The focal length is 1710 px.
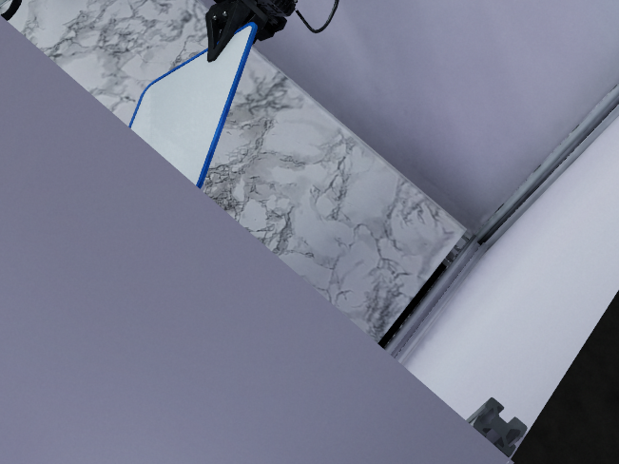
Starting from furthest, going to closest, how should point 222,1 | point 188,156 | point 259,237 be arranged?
point 259,237
point 222,1
point 188,156

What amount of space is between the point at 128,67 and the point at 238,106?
0.172 m

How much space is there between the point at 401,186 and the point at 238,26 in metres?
0.537

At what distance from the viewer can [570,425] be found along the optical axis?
3.514 metres

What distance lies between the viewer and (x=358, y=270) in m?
2.403

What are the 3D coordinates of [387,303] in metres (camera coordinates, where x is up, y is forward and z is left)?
(-0.100, 2.392, -0.109)

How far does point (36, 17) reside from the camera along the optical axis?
7.836ft

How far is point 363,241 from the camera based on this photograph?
2.439 metres

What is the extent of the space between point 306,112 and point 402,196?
189 mm

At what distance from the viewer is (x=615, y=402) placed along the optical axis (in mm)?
3613

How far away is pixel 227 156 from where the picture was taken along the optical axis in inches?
94.84

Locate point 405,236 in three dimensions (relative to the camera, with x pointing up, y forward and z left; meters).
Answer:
(-0.006, 2.485, -0.139)

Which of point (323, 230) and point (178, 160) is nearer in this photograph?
point (178, 160)

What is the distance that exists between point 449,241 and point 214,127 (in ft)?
2.176

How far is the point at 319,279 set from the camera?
2.359 metres

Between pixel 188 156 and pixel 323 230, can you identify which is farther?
pixel 323 230

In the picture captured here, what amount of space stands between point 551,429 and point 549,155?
3.772 feet

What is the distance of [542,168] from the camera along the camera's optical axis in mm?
2452

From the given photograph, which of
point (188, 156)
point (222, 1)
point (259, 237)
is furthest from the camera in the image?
point (259, 237)

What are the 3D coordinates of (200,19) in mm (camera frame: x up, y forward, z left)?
(317, 2543, 163)

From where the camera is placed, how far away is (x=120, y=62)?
2.415 m

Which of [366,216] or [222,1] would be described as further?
[366,216]

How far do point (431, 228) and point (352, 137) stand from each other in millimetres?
181
